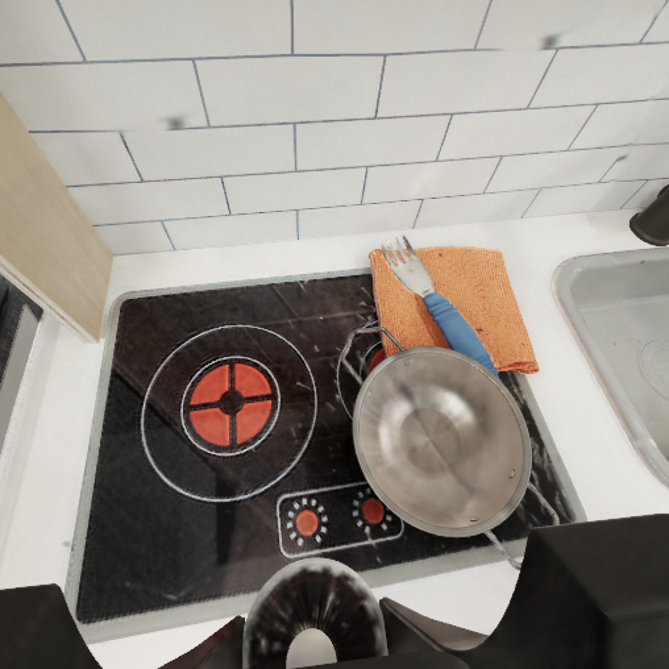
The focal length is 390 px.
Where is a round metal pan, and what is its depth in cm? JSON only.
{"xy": [468, 445], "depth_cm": 23.6}
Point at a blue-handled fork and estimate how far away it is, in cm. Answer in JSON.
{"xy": [414, 278], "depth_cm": 29.1}
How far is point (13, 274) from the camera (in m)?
0.195
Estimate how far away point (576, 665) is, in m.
0.039
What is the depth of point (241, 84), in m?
0.207
